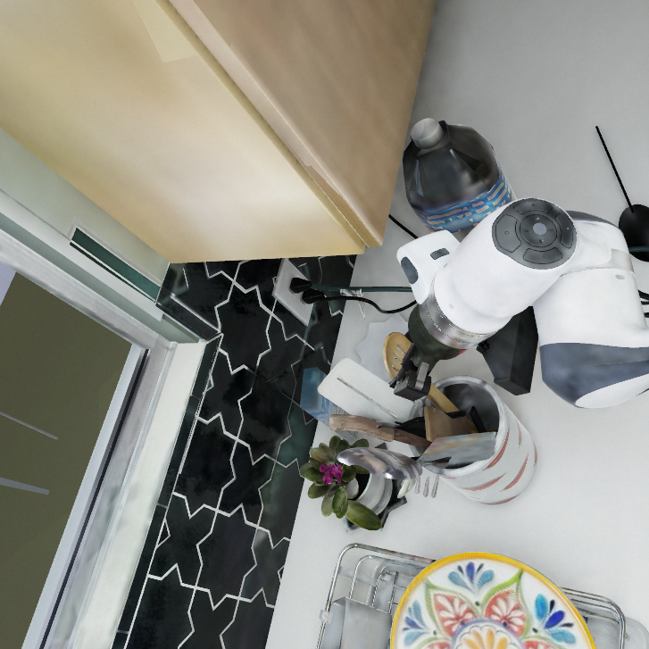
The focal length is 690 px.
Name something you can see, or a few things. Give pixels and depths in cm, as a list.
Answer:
- black spoon (647,222): 109.8 cm
- cooking utensil (481,450): 83.7 cm

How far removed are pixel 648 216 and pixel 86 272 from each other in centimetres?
85.9

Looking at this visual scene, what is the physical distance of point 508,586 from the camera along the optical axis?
842 millimetres

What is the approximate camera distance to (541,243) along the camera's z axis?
574 millimetres

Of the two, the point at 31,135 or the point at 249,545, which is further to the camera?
the point at 249,545

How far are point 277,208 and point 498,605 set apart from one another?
1.819 ft

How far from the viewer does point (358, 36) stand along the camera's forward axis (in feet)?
2.456

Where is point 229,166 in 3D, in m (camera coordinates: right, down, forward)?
(-0.096, -0.160, 0.694)

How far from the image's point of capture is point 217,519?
1004 millimetres

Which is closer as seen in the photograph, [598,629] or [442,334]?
[442,334]

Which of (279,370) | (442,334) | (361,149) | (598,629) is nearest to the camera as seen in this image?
(442,334)

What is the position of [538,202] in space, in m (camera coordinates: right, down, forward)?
(0.185, -0.106, 0.591)

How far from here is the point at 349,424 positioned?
83.0 centimetres

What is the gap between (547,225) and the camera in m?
0.581

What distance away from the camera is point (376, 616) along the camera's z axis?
953 mm

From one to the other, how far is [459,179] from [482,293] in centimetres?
46.4

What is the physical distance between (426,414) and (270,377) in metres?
0.372

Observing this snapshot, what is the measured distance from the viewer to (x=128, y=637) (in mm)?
857
